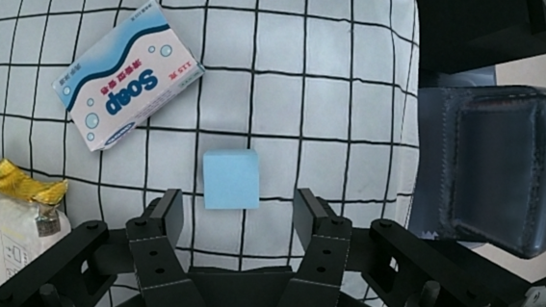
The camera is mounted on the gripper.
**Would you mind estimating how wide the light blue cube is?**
About 1.4 inches

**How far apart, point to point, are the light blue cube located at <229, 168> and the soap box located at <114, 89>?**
About 3.6 inches

